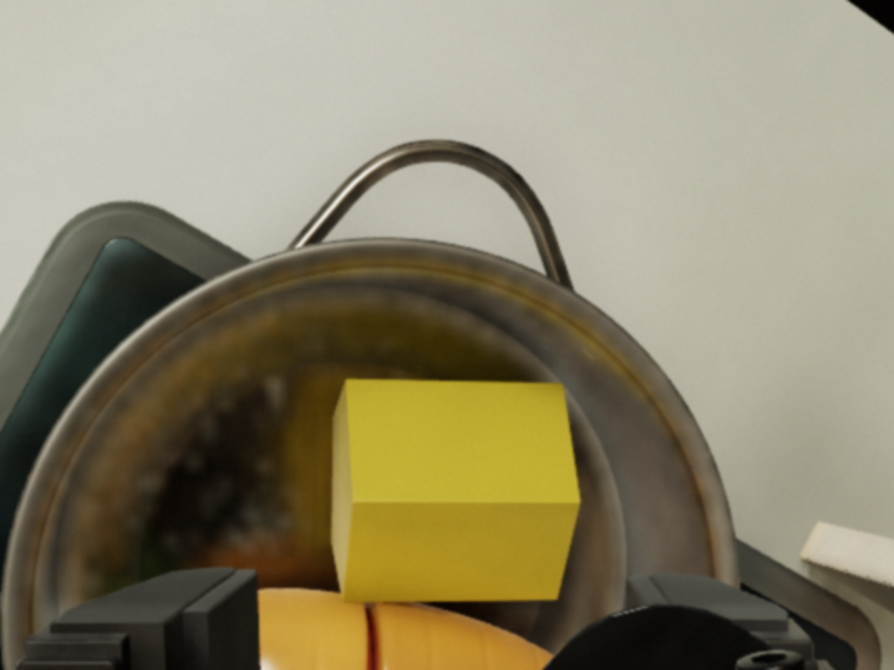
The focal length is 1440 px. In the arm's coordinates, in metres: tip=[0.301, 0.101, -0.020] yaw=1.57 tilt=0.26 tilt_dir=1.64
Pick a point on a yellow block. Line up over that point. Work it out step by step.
Yellow block: at (408, 520)
Going straight down, the gripper lands at: (376, 580)
Offset right in the image ≈ 0.004 m
Offset up in the image ≈ 0.012 m
Image right, in the arm's axes = (cos(yaw), sin(yaw)) = (cos(1.57), sin(1.57)) = (0.001, 1.000)
Image up, in the arm's axes = (-sin(yaw), cos(yaw)) = (-1.000, 0.001)
Move = offset right · image right + offset up · image up = 0.004 · (0.001, 1.000) + 0.012 · (-1.000, 0.001) = (-0.012, 0.004) m
Goal = tip + move = (0.301, 0.101) + (-0.012, 0.004) = (0.289, 0.105) m
Length of the move = √((-0.012)² + 0.004²) = 0.013 m
Lined up to begin with (within 0.02 m)? 0.013 < 0.02, so yes
